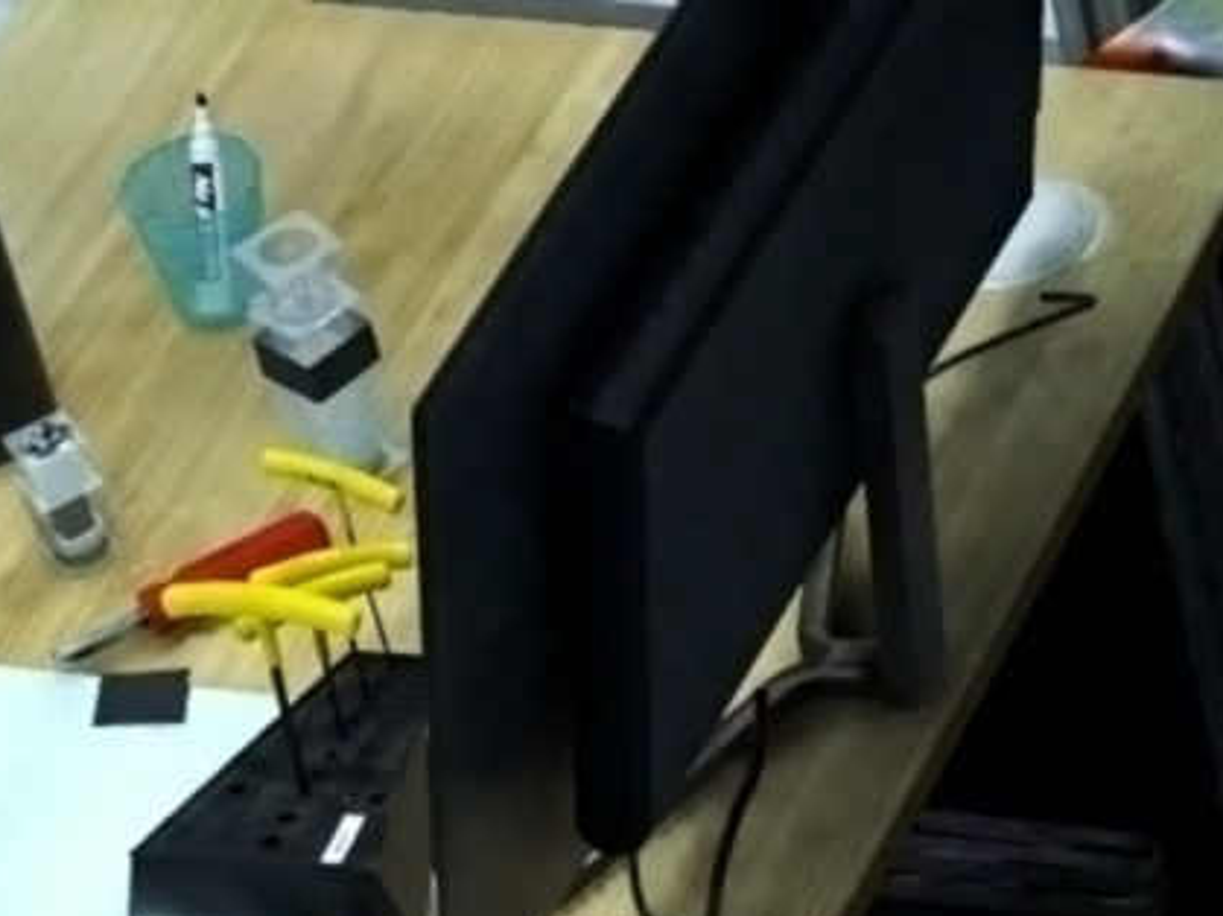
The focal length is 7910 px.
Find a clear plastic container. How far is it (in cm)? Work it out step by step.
Location: (322, 336)
Endpoints: (260, 369), (373, 334)
Apparent size = √((373 − 260)² + (369 − 334)²) = 118 px
Real size ≈ 6.2 cm
Distance from the camera = focal length × real size / apparent size = 7910 × 6.2 / 118 = 415.6 cm
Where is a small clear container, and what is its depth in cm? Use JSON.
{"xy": [65, 541], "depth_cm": 408.5}
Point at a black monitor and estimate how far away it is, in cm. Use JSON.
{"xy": [774, 328], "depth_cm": 359.9}
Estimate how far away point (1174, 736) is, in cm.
493.7
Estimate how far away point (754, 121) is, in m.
3.584
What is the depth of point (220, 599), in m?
3.799
